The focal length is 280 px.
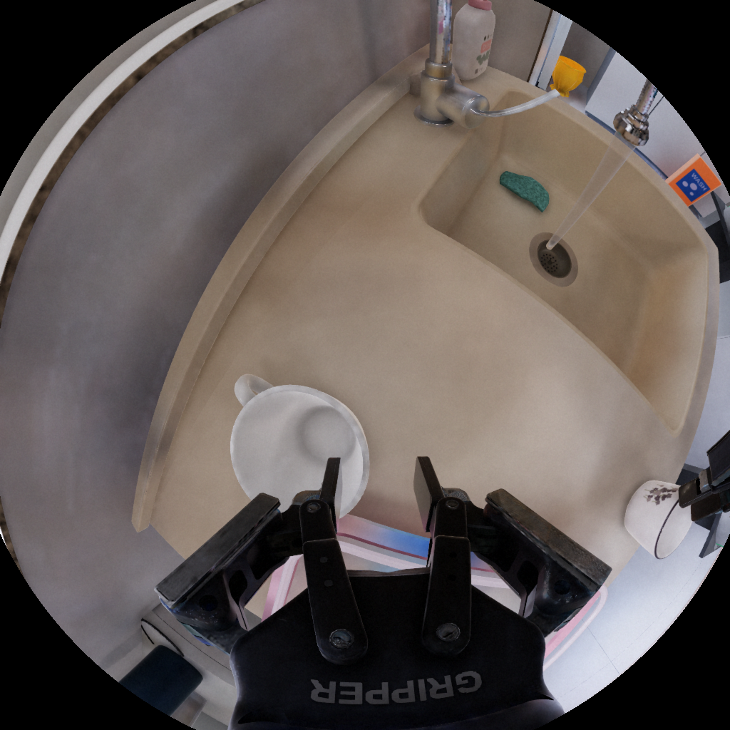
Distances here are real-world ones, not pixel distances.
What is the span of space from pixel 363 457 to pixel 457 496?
0.191ft

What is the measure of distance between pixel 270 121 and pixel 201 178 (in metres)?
0.088

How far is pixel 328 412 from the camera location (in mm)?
231

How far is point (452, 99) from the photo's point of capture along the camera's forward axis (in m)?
0.187

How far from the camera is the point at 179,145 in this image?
0.401ft

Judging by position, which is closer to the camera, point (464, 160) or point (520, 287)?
point (520, 287)

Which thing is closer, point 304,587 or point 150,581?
point 304,587

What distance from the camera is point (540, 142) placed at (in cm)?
29.5

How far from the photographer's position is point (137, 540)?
270mm

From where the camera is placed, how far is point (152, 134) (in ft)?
0.320

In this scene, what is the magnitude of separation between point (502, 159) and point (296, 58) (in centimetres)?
40.0

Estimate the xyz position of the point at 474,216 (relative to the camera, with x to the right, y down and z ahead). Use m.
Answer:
(0.175, -0.238, 0.376)

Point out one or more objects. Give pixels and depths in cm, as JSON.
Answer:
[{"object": "pink rectangular container", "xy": [389, 533], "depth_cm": 18.6}, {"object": "green sponge", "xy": [535, 192], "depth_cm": 35.1}, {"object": "chrome tap", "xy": [435, 80], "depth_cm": 17.3}, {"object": "white mug", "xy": [644, 504], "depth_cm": 16.0}, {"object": "white soap bottle", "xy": [468, 70], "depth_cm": 21.4}]

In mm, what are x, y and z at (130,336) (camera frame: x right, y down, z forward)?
(-201, -24, 177)

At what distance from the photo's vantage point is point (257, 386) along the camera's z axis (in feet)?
0.661

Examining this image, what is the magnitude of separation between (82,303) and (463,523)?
258 mm

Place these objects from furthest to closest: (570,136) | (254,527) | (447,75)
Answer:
(570,136)
(447,75)
(254,527)

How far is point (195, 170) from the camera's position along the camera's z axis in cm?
15.0
